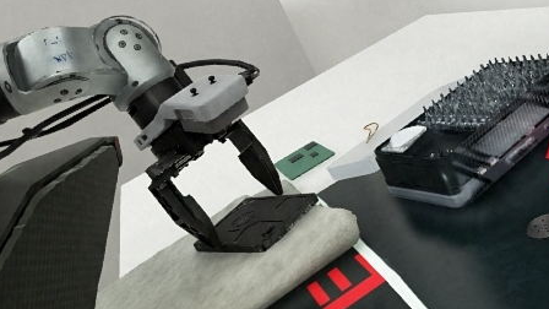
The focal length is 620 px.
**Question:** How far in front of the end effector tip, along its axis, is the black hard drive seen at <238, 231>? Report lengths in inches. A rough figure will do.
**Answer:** 12 inches

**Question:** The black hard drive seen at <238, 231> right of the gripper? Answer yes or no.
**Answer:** No

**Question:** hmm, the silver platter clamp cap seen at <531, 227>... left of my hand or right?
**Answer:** Right

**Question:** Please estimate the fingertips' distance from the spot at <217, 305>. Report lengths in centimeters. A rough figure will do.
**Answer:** 35 centimeters

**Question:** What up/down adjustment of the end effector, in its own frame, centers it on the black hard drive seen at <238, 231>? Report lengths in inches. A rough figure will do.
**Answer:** Down: 12 inches

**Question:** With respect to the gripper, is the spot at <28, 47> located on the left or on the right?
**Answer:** Left

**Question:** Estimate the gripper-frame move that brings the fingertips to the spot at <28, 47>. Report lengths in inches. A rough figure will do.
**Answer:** Left: 9 inches, down: 6 inches, forward: 14 inches

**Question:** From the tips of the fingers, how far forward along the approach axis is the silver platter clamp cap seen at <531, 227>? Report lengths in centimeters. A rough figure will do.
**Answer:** 18 centimeters

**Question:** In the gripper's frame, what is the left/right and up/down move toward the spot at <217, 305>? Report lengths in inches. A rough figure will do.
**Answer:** Left: 3 inches, down: 11 inches

